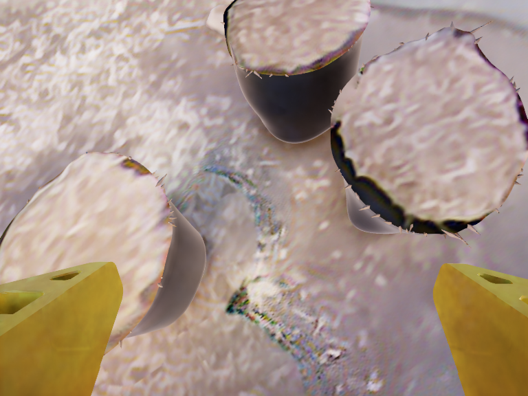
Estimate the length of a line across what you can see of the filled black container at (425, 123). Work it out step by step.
Physical size ≈ 10.9 cm
Edges: (403, 42), (458, 238)
Size in the image = √((458 − 403)² + (238 − 42)²) = 204 px
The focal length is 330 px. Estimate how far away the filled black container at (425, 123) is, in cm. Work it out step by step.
Depth = focal length × physical size / size in the image = 330 × 10.9 / 204 = 17.6 cm
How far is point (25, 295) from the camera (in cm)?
7.6
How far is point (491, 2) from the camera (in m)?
0.296
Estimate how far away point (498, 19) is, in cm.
29.1
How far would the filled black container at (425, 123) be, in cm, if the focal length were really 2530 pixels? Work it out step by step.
Depth = focal length × physical size / size in the image = 2530 × 10.9 / 204 = 135.2 cm
